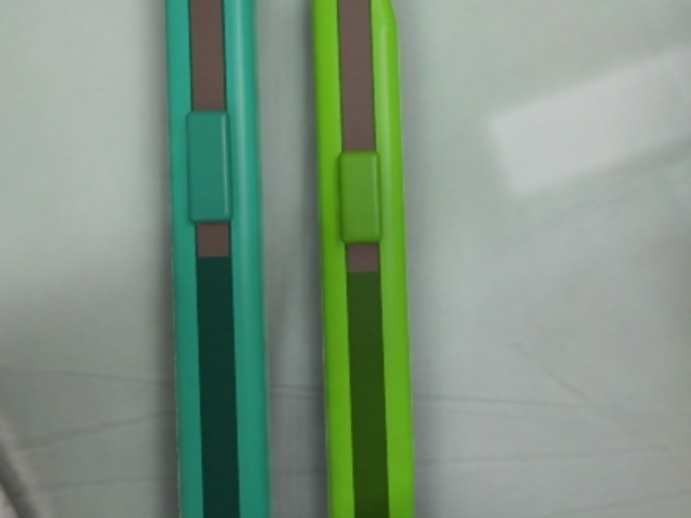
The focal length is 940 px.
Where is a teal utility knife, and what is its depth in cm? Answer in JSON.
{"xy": [221, 482], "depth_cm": 13.8}
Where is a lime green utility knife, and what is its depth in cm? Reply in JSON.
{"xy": [369, 455], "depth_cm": 13.8}
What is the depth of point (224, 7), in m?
0.14
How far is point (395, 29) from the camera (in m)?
0.14
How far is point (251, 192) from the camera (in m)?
0.14
